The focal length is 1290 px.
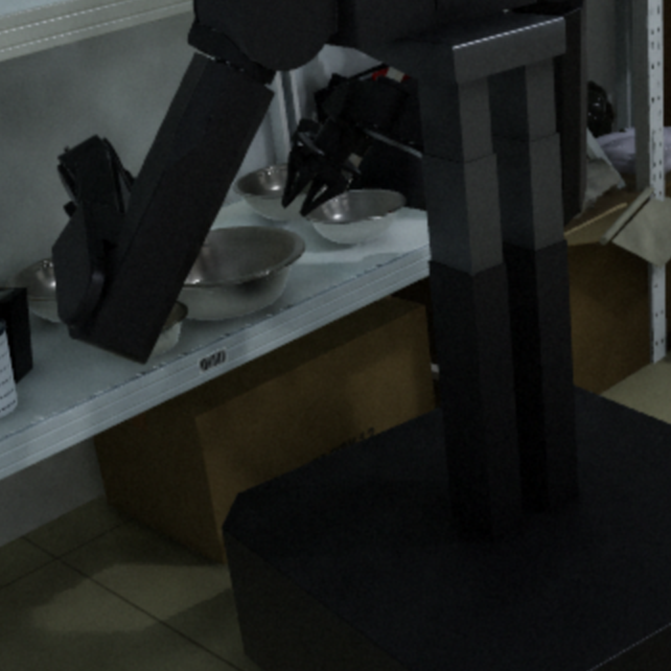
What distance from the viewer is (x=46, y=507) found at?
2.244m

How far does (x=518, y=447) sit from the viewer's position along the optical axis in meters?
1.645

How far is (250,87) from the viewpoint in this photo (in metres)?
1.364

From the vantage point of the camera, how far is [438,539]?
63.14 inches

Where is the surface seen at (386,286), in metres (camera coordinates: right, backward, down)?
(0.077, -1.967, -0.074)

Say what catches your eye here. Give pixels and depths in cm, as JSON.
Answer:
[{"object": "small steel bowl", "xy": [344, 209], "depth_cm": 216.0}]

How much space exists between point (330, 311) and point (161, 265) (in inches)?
21.36

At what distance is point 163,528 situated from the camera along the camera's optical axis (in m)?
2.155

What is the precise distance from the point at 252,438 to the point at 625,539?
68.7cm

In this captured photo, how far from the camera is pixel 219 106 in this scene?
135.6 centimetres

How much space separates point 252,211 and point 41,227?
1.254 feet

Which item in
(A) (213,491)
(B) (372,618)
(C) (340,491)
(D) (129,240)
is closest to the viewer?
(D) (129,240)

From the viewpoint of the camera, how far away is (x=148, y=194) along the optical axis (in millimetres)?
1369

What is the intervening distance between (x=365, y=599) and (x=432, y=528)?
0.168 m

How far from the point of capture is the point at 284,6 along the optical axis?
1352mm

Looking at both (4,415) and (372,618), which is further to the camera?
(4,415)

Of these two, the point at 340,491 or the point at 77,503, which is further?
the point at 77,503

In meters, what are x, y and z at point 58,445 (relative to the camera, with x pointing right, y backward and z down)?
(-0.349, -1.607, 0.139)
